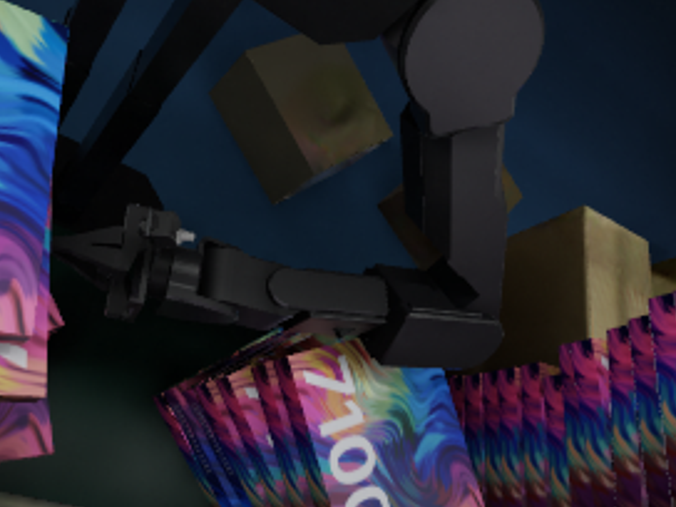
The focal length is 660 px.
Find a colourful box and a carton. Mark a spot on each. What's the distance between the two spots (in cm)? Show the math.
Colourful box: at (396, 480), depth ≈ 86.3 cm
Carton: at (319, 105), depth ≈ 199.4 cm
Offset across the image ≈ 91.7 cm
Depth offset = 199.4 - 86.3 = 113.1 cm
Straight-line distance = √(offset across the image² + depth offset²) = √(91.7² + 113.1²) = 145.6 cm
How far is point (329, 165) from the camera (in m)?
1.967
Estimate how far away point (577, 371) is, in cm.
93.6
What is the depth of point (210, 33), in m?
0.724
